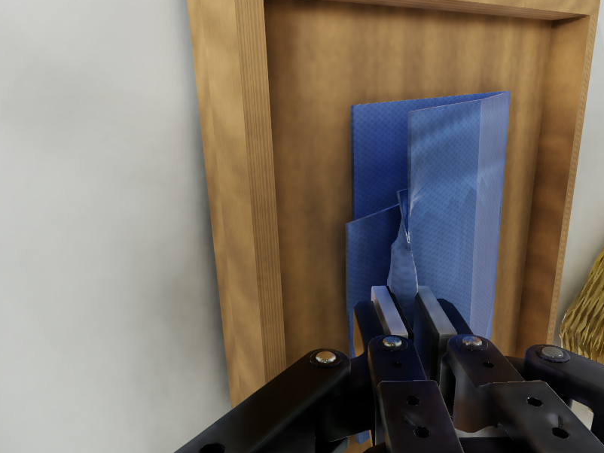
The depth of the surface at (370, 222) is 17 cm.
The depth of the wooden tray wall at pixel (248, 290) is 14 cm.
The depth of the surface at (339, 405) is 11 cm.
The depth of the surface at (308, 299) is 17 cm.
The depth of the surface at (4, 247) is 12 cm.
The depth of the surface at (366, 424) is 12 cm.
